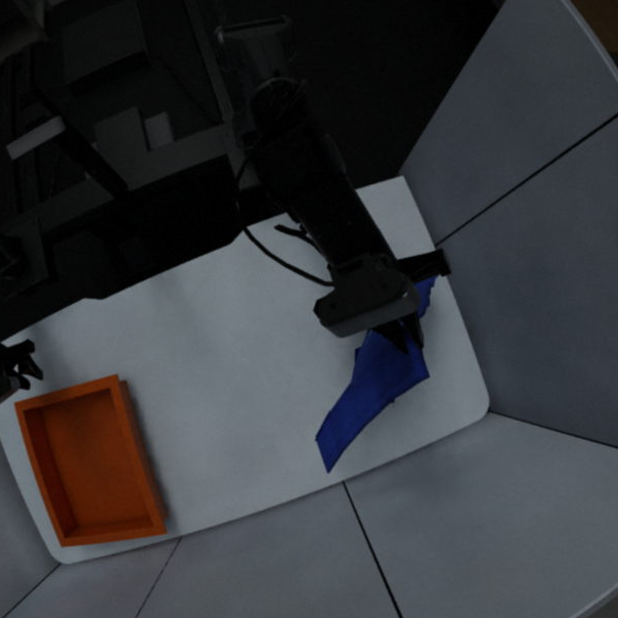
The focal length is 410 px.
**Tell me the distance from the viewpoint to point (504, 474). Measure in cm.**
56.6 cm

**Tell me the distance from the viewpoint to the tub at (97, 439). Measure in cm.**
81.6 cm

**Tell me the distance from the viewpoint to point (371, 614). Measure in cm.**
36.3 cm

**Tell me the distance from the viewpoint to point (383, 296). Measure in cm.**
29.8 cm

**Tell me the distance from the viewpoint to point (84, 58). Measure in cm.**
85.4 cm

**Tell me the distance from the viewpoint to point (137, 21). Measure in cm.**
87.2 cm

